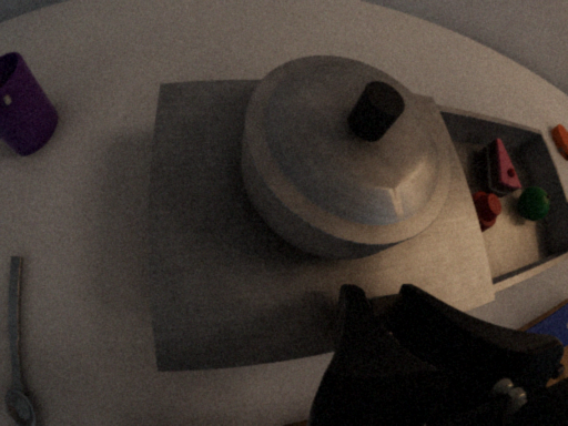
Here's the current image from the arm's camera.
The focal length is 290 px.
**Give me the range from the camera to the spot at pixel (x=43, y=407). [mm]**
~107 mm

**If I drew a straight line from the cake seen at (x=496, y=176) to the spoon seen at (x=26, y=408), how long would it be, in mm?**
~393 mm

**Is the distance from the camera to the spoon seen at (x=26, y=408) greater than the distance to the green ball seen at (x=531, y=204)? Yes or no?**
No

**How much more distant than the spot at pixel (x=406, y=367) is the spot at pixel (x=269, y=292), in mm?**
~68 mm

